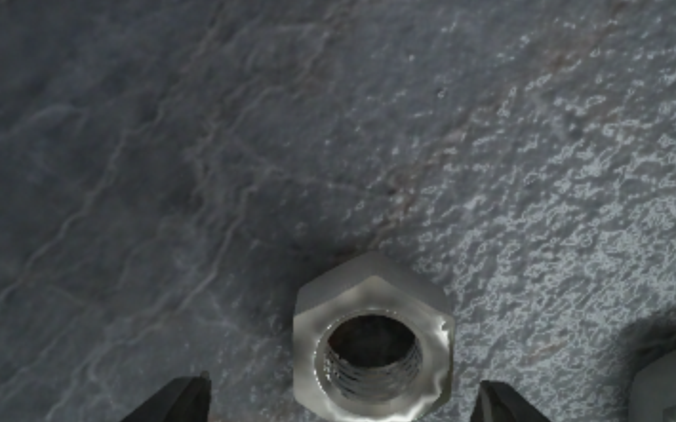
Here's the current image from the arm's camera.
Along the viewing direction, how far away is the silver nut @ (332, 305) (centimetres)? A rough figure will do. 10 centimetres
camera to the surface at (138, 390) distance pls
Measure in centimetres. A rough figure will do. 12 centimetres
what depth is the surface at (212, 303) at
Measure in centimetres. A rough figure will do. 11 centimetres
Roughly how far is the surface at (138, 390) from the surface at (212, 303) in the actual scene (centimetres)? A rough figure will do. 2 centimetres
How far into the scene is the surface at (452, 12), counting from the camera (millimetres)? 97 millimetres
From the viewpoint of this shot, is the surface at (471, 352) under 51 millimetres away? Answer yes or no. no
